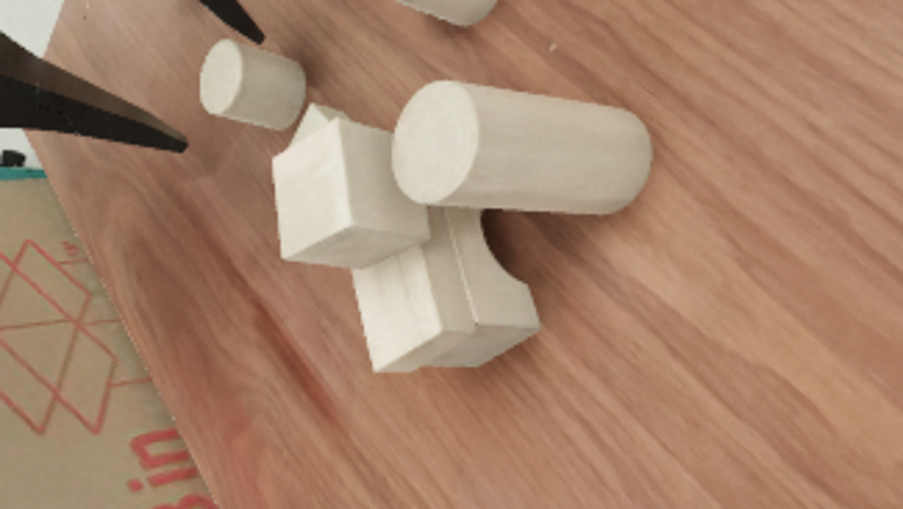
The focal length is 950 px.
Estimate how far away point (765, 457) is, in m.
0.233
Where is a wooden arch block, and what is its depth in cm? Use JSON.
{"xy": [501, 321], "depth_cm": 27.1}
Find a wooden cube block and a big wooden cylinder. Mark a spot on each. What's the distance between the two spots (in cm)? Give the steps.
Wooden cube block: at (345, 176), depth ≈ 23.9 cm
Big wooden cylinder: at (526, 168), depth ≈ 23.6 cm
Gap across the image ≈ 4.6 cm
Depth gap = 23.9 − 23.6 = 0.3 cm
Distance = √(gap across the image² + depth gap²) = √(4.6² + 0.3²) = 4.6 cm
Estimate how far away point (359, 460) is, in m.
0.334
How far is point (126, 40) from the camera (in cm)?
48.7
